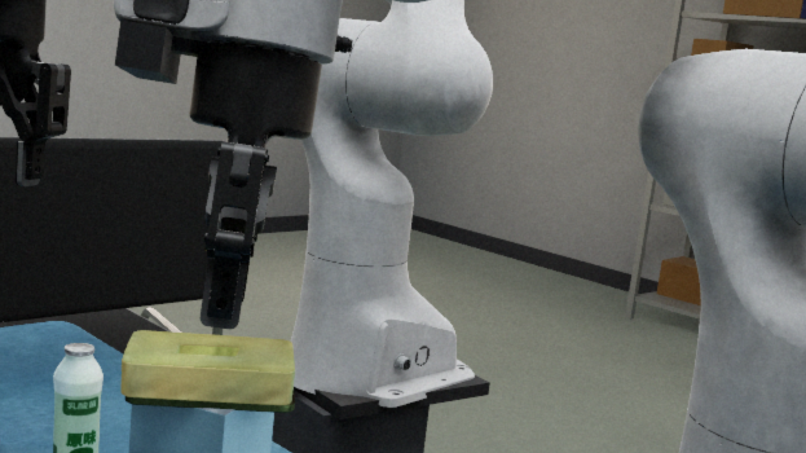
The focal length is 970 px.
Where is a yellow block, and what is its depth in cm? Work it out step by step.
Location: (242, 370)
Edges: (121, 366), (294, 376)
Apparent size = sqrt((294 - 121)^2 + (376 - 366)^2) = 173 px
Physical size ≈ 10.7 cm
Depth = focal length * physical size / apparent size = 970 * 10.7 / 173 = 60.0 cm
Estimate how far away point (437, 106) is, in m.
0.932
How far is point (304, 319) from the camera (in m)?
1.032
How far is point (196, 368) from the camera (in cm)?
60.5
